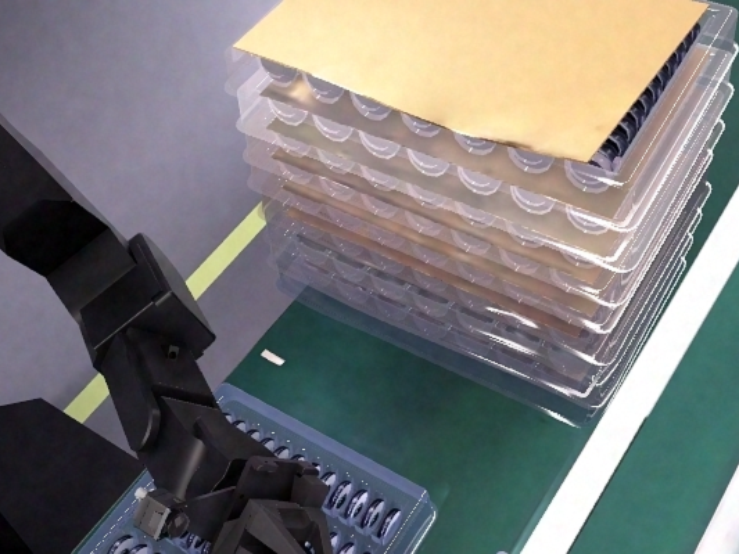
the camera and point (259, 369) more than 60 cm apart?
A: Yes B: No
A

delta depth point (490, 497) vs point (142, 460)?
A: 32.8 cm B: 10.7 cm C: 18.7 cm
C

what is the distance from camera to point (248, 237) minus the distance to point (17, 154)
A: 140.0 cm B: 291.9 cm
A

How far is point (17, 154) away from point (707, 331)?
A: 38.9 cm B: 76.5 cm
B

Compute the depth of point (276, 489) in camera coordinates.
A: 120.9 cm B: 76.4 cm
B

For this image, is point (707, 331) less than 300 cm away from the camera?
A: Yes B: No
A

